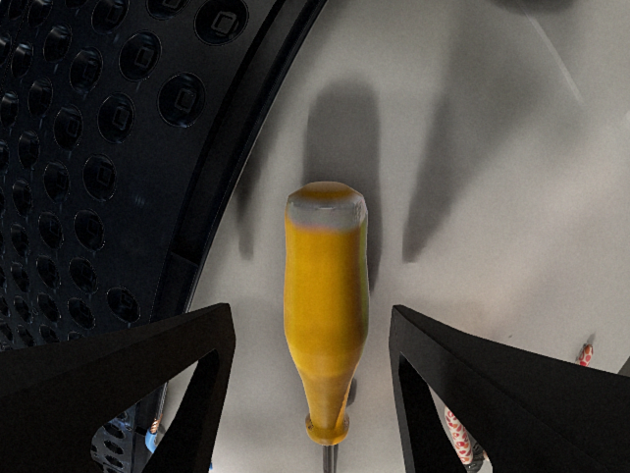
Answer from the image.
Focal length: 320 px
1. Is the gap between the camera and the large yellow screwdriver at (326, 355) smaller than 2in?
No
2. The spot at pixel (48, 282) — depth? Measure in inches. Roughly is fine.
About 4in.
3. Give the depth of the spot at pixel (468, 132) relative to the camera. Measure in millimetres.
The depth is 82mm.
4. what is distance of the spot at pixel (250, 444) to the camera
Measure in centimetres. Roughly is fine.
Roughly 13cm from the viewpoint.
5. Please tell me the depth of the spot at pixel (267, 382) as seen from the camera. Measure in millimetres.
Maybe 118mm.
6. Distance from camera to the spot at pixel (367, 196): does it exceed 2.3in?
Yes
